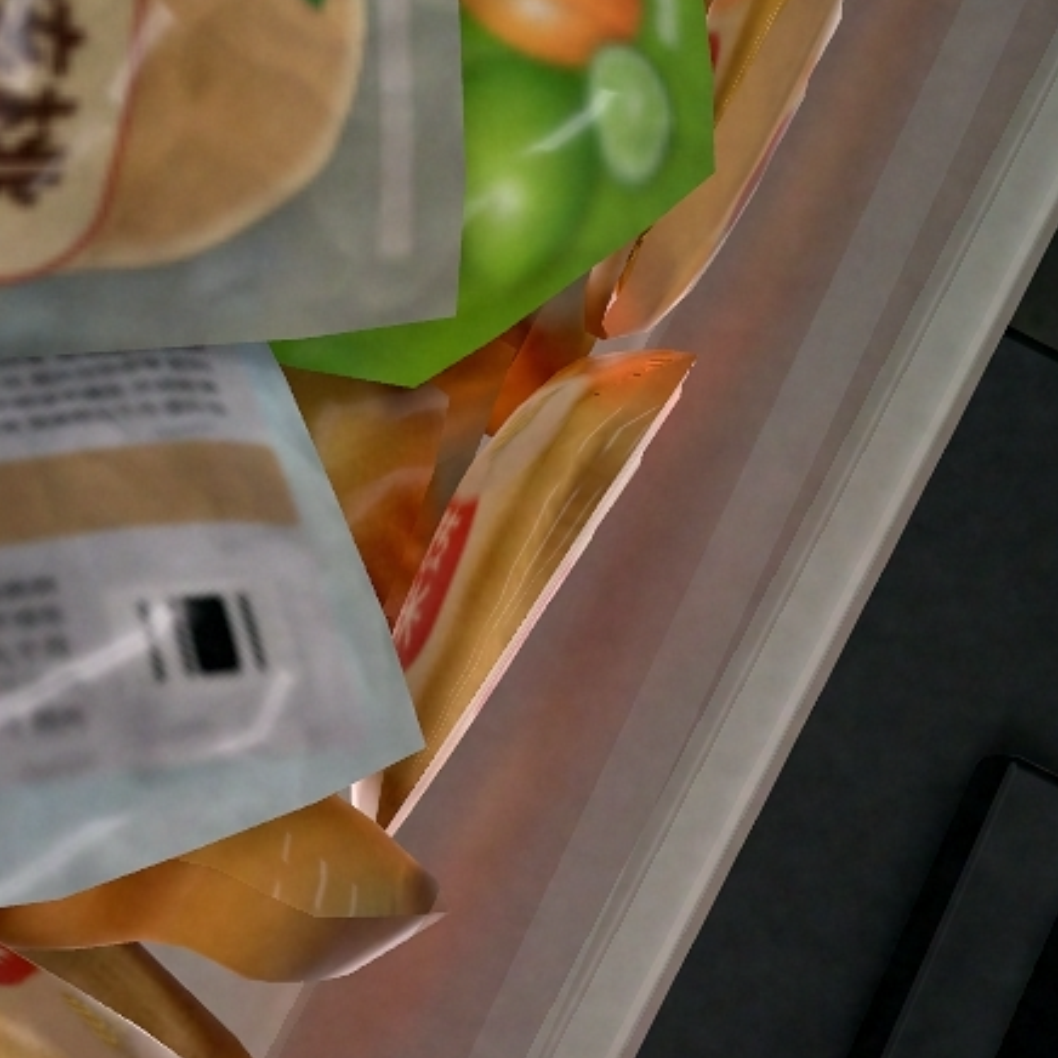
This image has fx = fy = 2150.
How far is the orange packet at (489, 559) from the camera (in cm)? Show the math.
True size ≈ 2.1 cm
Opposite edges: (438, 526), (550, 599)
Apparent size = √((550 - 438)² + (599 - 526)²) = 134 px
Depth = focal length · true size / apparent size = 2150 · 2.1 / 134 = 33.7 cm
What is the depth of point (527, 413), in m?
0.335
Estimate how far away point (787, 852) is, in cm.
85.5
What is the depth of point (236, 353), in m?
0.324
